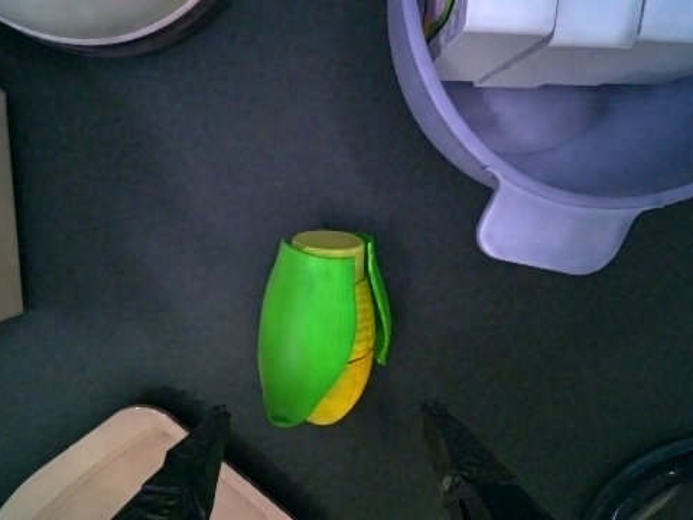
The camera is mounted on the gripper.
In three-dimensional space, how far apart are point (x=517, y=314) and the white block at pixel (x=614, y=33)? Answer in a sentence. They're about 107 mm apart.
Checking: how far is point (x=38, y=179) from my camera right now? Tell me briefly. 131 mm from the camera.
Between the white block at pixel (x=614, y=33) and point (x=677, y=172), which is nearer the lens? Answer in a sentence. The white block at pixel (x=614, y=33) sits closer.
depth of point (x=517, y=314)
Tell me briefly. 160 mm, roughly.
Which one is less deep in the scene, point (x=171, y=423) or point (x=378, y=496)? Answer in a sentence. It looks like point (x=171, y=423) is nearer.
